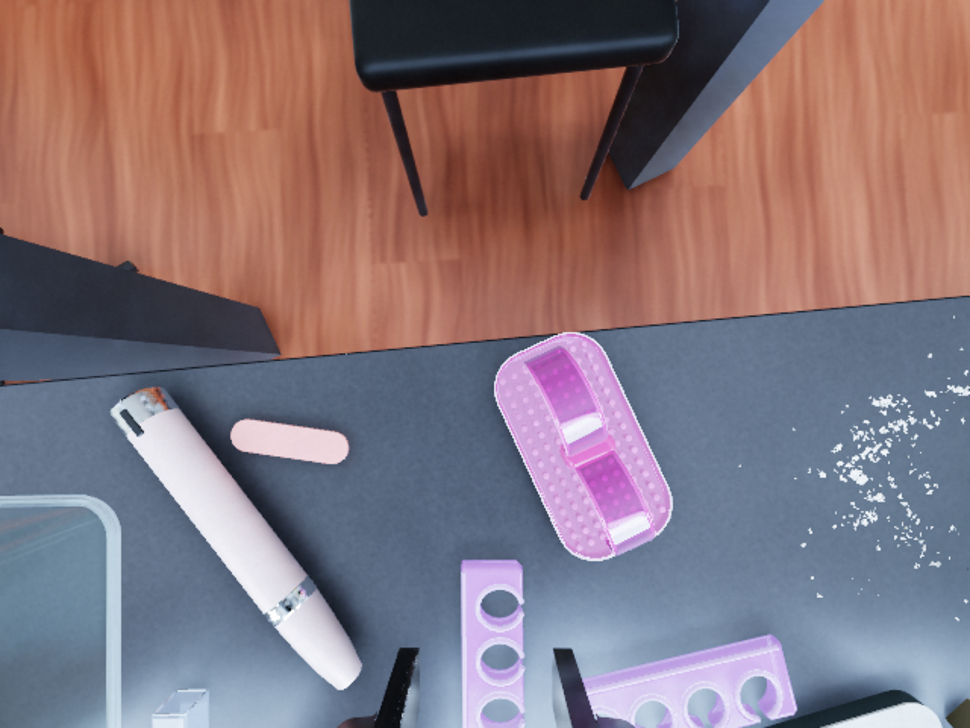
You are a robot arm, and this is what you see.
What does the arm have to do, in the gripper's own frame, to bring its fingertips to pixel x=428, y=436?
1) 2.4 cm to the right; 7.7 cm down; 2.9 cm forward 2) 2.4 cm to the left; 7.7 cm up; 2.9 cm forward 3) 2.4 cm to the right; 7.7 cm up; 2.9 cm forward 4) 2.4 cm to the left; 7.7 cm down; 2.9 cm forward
2
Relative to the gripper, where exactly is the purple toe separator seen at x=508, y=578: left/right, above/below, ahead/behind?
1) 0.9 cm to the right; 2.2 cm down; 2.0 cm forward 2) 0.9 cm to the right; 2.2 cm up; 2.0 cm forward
2
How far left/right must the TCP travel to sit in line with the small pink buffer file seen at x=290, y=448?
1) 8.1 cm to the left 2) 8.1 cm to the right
1
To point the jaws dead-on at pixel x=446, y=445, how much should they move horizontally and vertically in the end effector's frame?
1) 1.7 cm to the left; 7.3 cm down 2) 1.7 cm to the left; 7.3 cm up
2
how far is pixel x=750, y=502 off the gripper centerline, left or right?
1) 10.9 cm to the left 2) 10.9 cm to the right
2
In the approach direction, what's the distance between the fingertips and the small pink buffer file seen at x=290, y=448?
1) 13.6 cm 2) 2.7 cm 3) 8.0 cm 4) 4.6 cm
2
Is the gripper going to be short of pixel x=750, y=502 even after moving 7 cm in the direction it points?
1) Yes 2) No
2
